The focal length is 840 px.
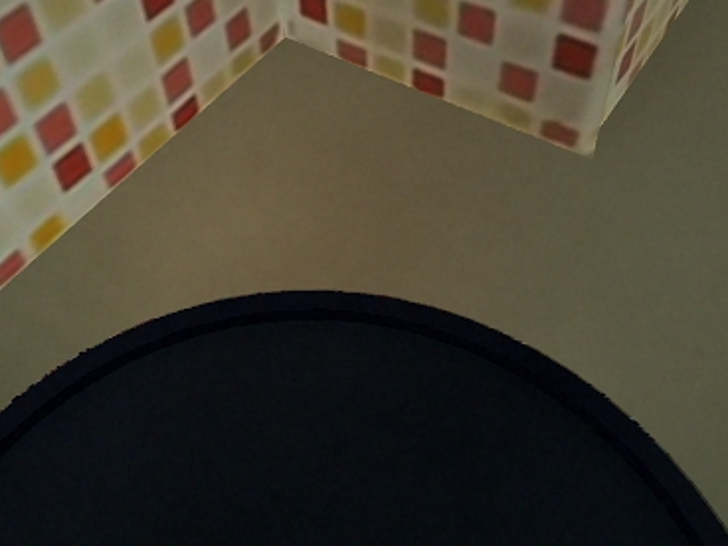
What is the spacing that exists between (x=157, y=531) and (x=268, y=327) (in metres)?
0.026

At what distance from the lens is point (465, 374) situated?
0.095 m

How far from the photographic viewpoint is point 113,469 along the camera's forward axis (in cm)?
8.6

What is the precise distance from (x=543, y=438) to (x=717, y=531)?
0.060ft

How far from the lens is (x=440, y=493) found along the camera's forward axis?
0.284 ft

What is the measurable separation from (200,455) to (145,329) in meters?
0.017

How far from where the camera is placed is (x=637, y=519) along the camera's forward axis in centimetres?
8.6

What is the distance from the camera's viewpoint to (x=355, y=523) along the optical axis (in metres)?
0.084

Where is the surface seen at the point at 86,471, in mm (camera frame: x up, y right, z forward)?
(-21, -29, 86)

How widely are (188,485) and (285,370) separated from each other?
0.65 inches

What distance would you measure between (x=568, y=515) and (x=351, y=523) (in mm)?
22

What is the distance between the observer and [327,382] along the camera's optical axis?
0.094m

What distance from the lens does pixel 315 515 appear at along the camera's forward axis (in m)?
0.085

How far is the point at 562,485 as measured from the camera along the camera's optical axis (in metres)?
0.088

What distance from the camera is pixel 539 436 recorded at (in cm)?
9.1

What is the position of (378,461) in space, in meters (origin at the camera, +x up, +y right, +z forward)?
(-0.020, 0.001, 0.088)

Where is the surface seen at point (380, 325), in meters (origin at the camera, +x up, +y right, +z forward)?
(-0.006, 0.002, 0.098)
